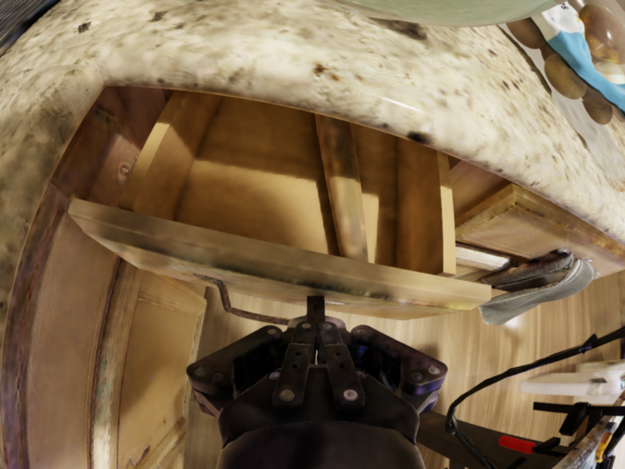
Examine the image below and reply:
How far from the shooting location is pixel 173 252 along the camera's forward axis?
0.160 metres

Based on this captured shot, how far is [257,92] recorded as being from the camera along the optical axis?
143mm

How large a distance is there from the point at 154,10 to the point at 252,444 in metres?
0.251

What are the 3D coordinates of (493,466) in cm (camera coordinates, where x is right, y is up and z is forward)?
(11.2, -14.3, 10.8)

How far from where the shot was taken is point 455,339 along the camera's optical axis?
106.2 cm

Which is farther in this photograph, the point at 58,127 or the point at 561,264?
the point at 561,264

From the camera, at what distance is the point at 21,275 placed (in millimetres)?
118

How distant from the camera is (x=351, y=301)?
8.06 inches

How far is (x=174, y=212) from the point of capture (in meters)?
0.261

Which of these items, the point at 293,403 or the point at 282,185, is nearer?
the point at 293,403

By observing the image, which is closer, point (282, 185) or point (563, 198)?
point (563, 198)

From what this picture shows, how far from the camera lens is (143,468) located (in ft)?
1.051

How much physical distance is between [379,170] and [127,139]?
291 mm

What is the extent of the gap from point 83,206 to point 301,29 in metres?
0.183

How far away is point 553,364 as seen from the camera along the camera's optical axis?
1.125 meters

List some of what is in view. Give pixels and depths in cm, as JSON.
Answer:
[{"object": "white elongated block", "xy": [590, 387], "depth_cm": 64.4}, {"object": "grey towel", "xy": [523, 299], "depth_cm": 38.1}, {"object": "long brown stick", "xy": [348, 197], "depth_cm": 26.3}]

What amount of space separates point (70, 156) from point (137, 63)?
0.353ft

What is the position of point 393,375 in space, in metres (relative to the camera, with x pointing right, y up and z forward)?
(0.045, -0.077, 0.138)
